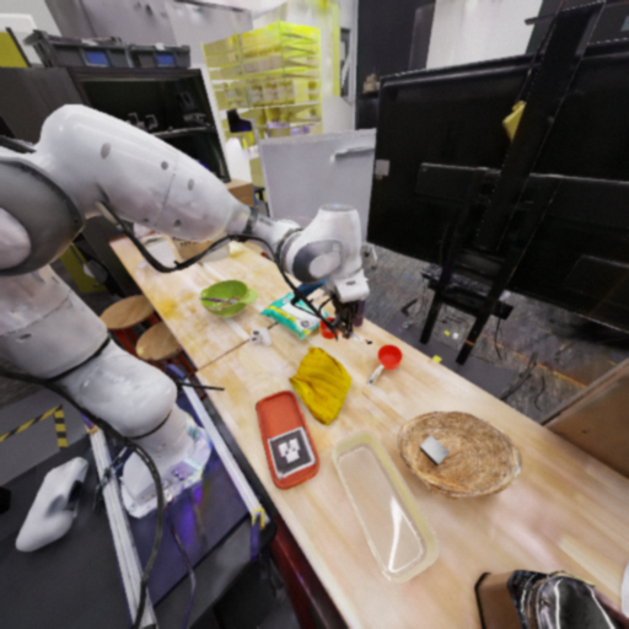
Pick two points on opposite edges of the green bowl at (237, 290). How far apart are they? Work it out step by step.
Actual span ≈ 18.8 cm
Edge pixels: (205, 309), (249, 287)
Span in pixels = √((249 − 205)² + (309 − 287)²) = 49 px
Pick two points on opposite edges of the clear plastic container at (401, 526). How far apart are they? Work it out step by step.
Actual span ≈ 11.7 cm
Edge pixels: (357, 518), (411, 491)
Span in pixels = √((411 − 357)² + (518 − 491)²) = 60 px
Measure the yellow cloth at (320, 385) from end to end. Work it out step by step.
Actual span ≈ 16.1 cm
Edge pixels: (297, 370), (344, 401)
Span in pixels = √((344 − 297)² + (401 − 370)²) = 56 px
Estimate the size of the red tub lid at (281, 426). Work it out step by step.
Actual span ≈ 24.2 cm
Edge pixels: (270, 394), (300, 483)
Span in pixels = √((300 − 270)² + (483 − 394)²) = 94 px
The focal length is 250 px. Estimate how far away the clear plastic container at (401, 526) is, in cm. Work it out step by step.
Distance = focal length × actual span / span in pixels = 250 × 11.7 / 60 = 48.8 cm
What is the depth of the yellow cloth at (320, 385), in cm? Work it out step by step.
Distance = focal length × actual span / span in pixels = 250 × 16.1 / 56 = 71.9 cm
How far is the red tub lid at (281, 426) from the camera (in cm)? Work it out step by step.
Distance = focal length × actual span / span in pixels = 250 × 24.2 / 94 = 64.4 cm
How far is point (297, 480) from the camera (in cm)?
55.5
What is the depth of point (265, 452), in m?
0.605
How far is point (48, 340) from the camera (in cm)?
33.1
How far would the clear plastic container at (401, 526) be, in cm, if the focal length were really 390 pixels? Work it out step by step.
Distance = focal length × actual span / span in pixels = 390 × 11.7 / 60 = 76.0 cm
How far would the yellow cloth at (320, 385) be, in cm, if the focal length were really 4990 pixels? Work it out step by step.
Distance = focal length × actual span / span in pixels = 4990 × 16.1 / 56 = 1434.6 cm
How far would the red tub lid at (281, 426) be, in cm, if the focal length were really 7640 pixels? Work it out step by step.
Distance = focal length × actual span / span in pixels = 7640 × 24.2 / 94 = 1966.9 cm
